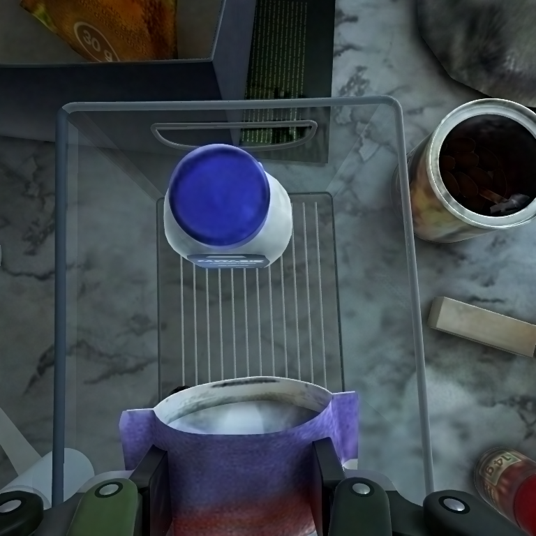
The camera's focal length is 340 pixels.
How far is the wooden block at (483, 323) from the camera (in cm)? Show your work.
Real size: about 2.5 cm
Opposite edges: (478, 342), (488, 310)
Size in pixels = sqrt((488 - 478)^2 + (342 - 310)^2) = 34 px
Depth = focal length * real size / size in pixels = 340 * 2.5 / 34 = 25.0 cm
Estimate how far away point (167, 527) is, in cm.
9.7
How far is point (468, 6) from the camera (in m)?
0.26
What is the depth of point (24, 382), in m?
0.25
